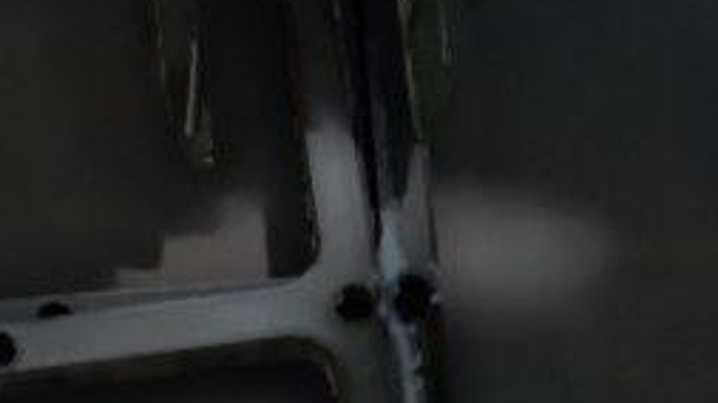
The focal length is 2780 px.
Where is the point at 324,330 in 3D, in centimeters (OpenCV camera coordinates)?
(-0.8, 2.9, 62.2)

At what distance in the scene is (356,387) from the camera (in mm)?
616

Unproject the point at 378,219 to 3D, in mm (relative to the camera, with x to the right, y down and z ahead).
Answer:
(5, 4, 644)

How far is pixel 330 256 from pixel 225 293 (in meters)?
0.027

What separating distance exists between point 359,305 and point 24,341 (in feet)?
0.249

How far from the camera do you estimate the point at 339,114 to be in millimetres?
643

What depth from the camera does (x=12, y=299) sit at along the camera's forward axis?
2.090 feet

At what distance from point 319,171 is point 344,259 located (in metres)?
0.023

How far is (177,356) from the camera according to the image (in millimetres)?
620

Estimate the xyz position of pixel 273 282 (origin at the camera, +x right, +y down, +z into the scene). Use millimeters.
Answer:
(-20, 19, 638)

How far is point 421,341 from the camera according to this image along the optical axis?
24.86 inches

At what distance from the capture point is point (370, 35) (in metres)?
0.663

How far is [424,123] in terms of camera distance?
2.064 feet

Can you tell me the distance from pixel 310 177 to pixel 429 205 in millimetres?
30

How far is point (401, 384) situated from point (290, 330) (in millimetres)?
28

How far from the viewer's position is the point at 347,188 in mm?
636

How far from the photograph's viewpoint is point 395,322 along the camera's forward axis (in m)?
0.634

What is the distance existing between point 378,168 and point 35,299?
0.279ft
